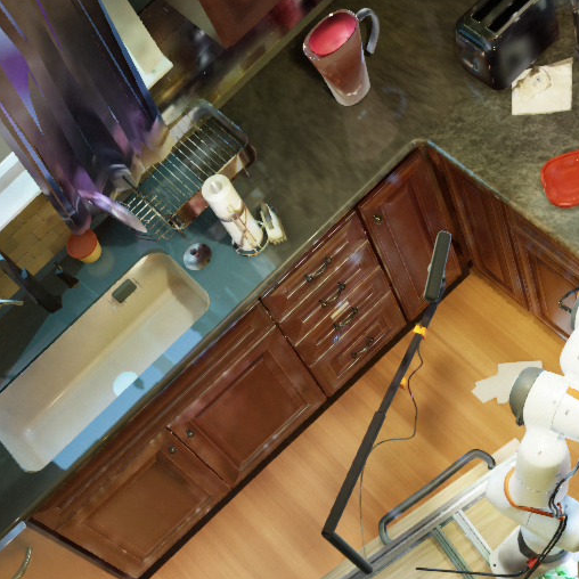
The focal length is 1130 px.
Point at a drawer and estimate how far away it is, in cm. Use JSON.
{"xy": [383, 323], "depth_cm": 373.7}
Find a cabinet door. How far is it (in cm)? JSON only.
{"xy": [247, 432], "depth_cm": 361.0}
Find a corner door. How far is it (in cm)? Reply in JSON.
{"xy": [391, 226], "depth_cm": 338.1}
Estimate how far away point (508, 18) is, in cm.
298.3
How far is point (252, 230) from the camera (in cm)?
312.2
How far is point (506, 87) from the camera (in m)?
3.112
